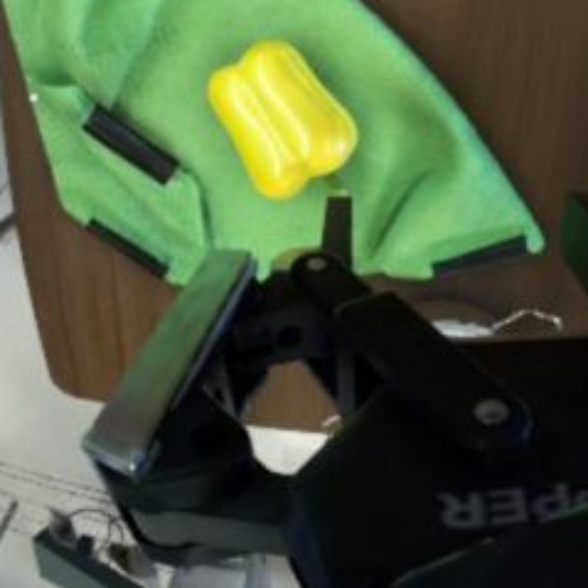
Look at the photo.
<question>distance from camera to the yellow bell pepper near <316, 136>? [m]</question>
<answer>0.198 metres</answer>
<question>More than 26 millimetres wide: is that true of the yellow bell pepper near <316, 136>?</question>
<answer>yes</answer>
